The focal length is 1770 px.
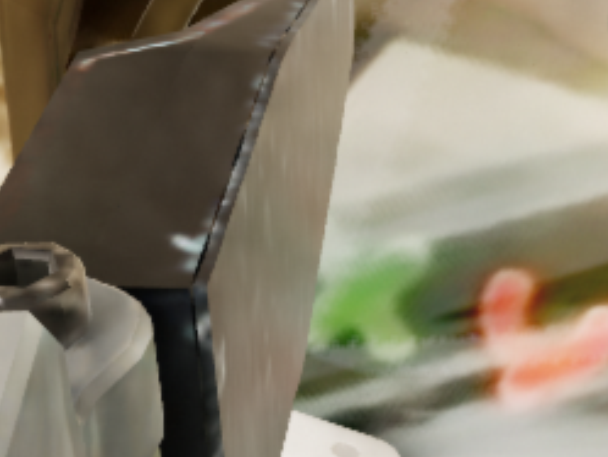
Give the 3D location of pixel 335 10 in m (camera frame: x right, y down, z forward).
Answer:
(0.002, -0.015, 0.126)

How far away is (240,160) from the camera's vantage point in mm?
91

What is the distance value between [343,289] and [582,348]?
0.034m

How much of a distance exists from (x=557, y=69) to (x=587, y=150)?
1.2cm

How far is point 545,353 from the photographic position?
0.788ft

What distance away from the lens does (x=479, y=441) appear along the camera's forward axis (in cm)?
24.8

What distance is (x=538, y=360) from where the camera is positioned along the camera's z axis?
0.241 m

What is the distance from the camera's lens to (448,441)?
0.249 m

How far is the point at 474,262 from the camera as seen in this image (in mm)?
237

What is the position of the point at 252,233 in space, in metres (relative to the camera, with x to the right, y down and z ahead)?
(-0.003, 0.000, 0.092)

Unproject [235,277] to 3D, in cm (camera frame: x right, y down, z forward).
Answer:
(-0.3, 0.2, 8.7)

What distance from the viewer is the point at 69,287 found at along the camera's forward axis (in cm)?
7.3

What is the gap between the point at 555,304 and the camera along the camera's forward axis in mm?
237

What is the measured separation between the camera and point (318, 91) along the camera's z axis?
0.117 metres

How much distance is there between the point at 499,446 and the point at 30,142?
0.536ft
